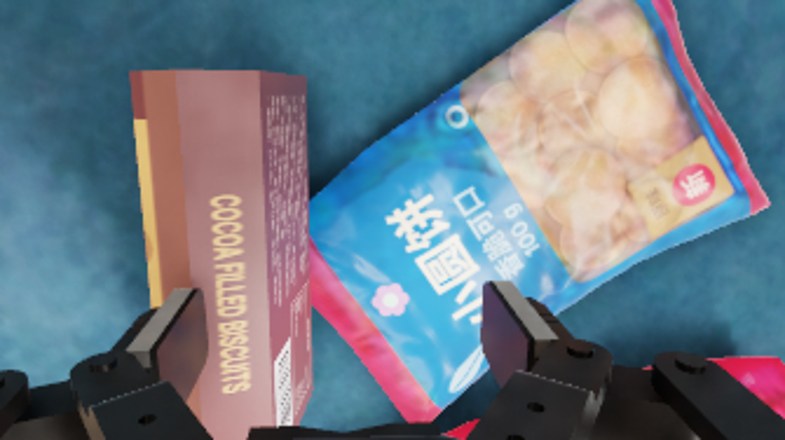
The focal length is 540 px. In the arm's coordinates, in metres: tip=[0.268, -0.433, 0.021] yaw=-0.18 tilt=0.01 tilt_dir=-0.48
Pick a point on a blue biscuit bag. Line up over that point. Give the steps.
Blue biscuit bag: pixel (493, 197)
Where the gripper would land: (342, 244)
Error right in the image ≈ 0.059 m
Error up in the image ≈ 0.018 m
Image right, in the arm's axes = (cos(yaw), sin(yaw)) = (cos(-0.18), sin(-0.18)) = (0.984, -0.179)
Image up, in the arm's axes = (-sin(yaw), cos(yaw)) = (0.179, 0.984)
Move = error right × image right + error up × image up = 0.059 × (0.984, -0.179) + 0.018 × (0.179, 0.984) = (0.061, 0.007) m
Target = tip + move = (0.268, -0.433) + (0.061, 0.007) = (0.329, -0.426) m
Distance to move = √(0.061² + 0.007²) = 0.061 m
Lined up to begin with (within 0.02 m)? 0.061 ≥ 0.02, so no
